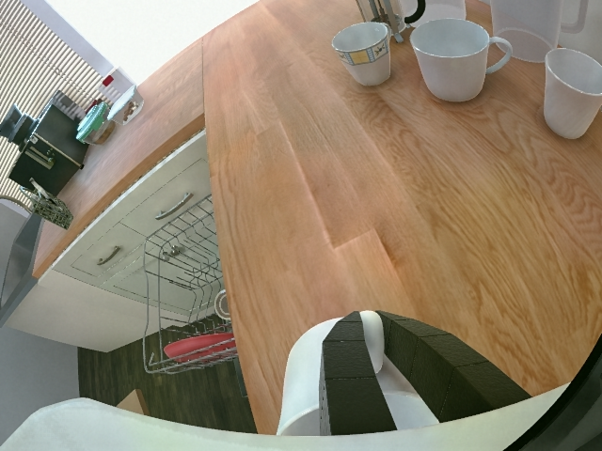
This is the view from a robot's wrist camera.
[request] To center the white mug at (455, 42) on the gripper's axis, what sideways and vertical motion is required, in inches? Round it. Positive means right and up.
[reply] +7, +11
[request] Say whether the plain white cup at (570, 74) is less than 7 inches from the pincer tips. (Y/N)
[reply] N.
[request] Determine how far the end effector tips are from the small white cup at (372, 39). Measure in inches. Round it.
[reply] 16
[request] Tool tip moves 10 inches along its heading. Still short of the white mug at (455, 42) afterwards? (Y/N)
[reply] N.
